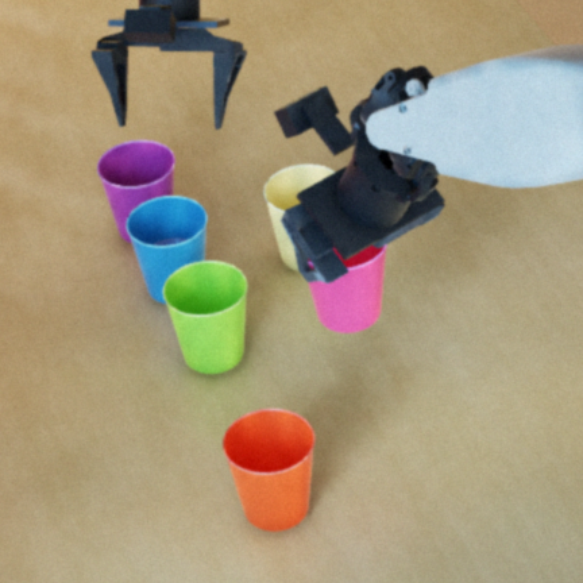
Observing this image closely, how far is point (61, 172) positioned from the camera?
2109 mm

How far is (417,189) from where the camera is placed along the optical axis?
1.527 meters

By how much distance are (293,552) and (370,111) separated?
0.395m

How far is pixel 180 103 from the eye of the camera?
2.186m

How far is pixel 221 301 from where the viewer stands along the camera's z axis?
6.139 feet

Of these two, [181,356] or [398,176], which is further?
[181,356]

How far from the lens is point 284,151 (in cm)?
210.6

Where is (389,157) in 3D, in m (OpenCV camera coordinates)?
(0.075, -0.104, 1.582)

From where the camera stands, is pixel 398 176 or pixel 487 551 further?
pixel 487 551

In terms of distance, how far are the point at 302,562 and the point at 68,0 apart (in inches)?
36.39

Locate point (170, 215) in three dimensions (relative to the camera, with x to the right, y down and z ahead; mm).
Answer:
(-115, -72, 1939)

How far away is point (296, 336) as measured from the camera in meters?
1.886

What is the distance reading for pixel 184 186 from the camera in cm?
207.3

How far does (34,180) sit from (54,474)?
432 mm

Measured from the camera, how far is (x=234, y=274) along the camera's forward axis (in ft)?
6.055

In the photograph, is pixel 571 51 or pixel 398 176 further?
pixel 398 176

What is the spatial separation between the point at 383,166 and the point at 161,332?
0.419m
